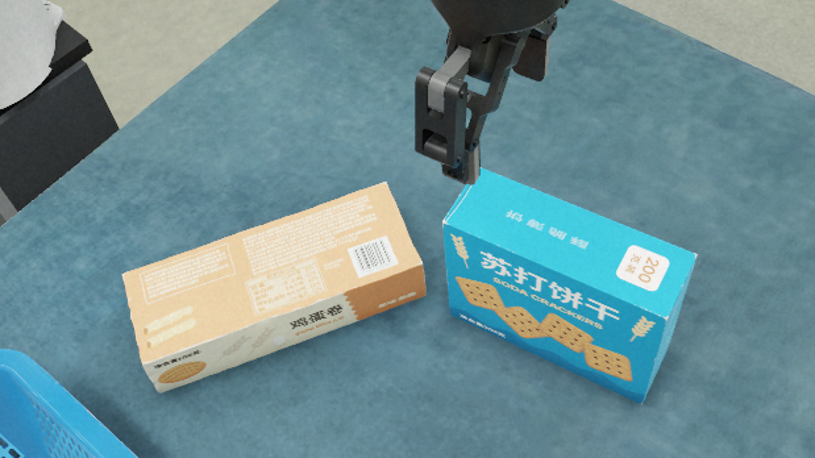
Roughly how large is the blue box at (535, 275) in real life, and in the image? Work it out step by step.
Real span ≈ 16.8 cm
Edges: (443, 238), (673, 331)
Span in pixels = √((673 - 443)² + (331 - 238)²) = 248 px
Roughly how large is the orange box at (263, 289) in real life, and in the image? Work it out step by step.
Real span ≈ 22.5 cm
Edges: (135, 335), (410, 238)
Span in pixels = √((410 - 135)² + (335 - 238)²) = 292 px
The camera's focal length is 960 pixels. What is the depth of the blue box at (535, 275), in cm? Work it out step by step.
Distance from the camera = focal length · real span / span in pixels = 960 · 16.8 / 248 = 65.0 cm
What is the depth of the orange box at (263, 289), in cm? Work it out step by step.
Distance from the camera = focal length · real span / span in pixels = 960 · 22.5 / 292 = 74.0 cm
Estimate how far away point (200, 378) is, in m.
0.76
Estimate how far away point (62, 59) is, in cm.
97.5
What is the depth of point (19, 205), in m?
1.02
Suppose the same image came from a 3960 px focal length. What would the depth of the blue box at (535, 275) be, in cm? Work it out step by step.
Distance from the camera = focal length · real span / span in pixels = 3960 · 16.8 / 248 = 268.3 cm
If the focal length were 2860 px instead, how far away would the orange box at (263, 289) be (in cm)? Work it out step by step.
Distance from the camera = focal length · real span / span in pixels = 2860 · 22.5 / 292 = 220.4 cm
